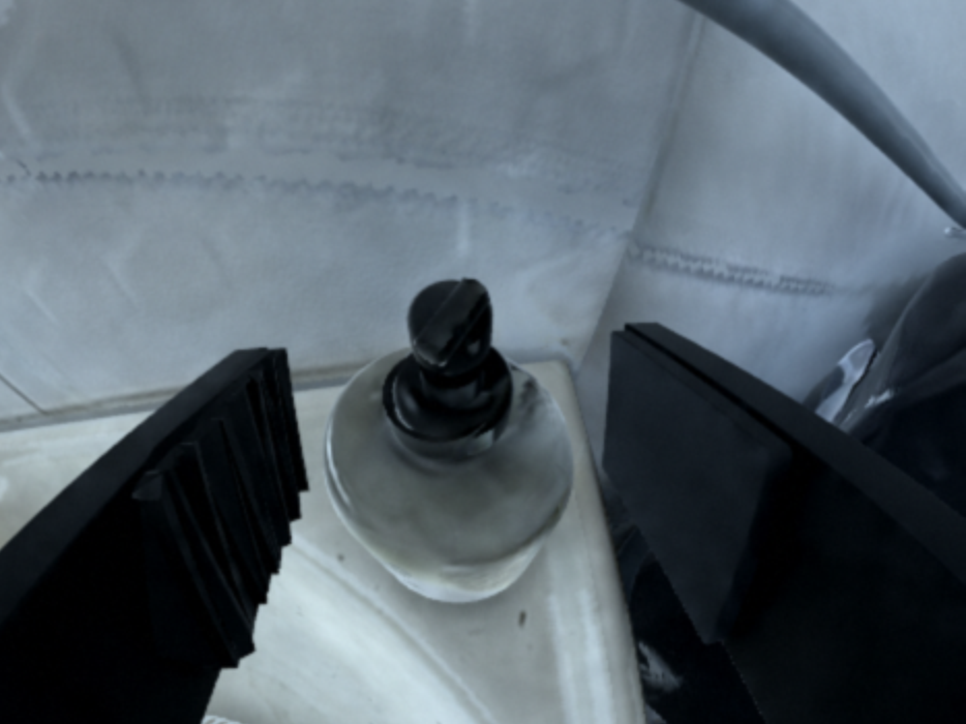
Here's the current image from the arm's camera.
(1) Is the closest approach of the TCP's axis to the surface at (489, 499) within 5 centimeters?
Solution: Yes.
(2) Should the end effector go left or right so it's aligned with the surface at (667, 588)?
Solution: Easy: right.
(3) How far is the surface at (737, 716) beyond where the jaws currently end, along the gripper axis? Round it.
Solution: Looks like 6 centimeters.
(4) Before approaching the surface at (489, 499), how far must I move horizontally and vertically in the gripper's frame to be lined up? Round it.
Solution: Move the gripper 1 centimeter right and 3 centimeters down.
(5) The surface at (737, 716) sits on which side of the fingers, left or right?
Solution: Hmm, right.
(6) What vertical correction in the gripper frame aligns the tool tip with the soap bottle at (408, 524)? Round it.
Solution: Move 4 centimeters down.
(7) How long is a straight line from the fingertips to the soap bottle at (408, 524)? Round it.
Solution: About 4 centimeters straight-line.
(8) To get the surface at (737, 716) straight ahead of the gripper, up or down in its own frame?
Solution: In the gripper's own frame, pointing straight at the surface at (737, 716) requires the gripper to move down.
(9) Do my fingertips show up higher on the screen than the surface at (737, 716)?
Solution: Yes.
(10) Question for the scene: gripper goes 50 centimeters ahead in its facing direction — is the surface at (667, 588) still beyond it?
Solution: No.
